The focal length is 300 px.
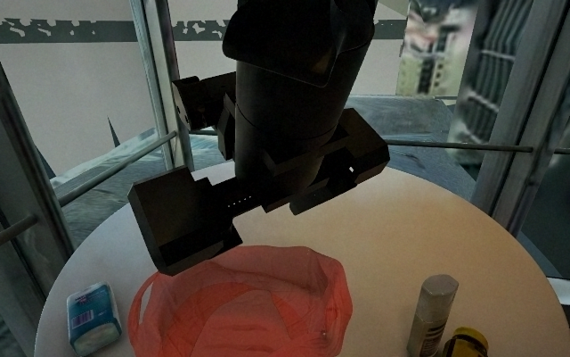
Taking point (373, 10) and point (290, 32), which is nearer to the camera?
point (290, 32)

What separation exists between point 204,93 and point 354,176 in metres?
0.12

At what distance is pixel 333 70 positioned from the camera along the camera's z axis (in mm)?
114

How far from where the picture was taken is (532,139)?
57.69 inches

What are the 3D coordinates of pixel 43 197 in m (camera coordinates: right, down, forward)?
(-0.751, 0.060, 0.924)

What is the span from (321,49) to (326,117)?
1.95 inches

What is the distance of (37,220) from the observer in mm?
948

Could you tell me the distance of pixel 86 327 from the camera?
15.71 inches

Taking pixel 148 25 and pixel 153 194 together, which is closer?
pixel 153 194

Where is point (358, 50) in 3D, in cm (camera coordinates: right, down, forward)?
(2.8, -4.8, 11.2)

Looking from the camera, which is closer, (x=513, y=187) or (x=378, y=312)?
(x=378, y=312)

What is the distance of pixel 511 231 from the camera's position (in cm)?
160.8

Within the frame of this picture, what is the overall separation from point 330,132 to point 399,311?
0.41m

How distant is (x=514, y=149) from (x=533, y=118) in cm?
18.2

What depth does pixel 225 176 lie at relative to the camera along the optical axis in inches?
35.54

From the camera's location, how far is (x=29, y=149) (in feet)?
2.86

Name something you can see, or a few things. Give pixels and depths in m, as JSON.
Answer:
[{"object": "tall white bottle", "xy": [426, 338], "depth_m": 0.374}, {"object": "teal packet", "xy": [88, 334], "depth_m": 0.395}]

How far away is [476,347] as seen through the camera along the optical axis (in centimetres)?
35.6
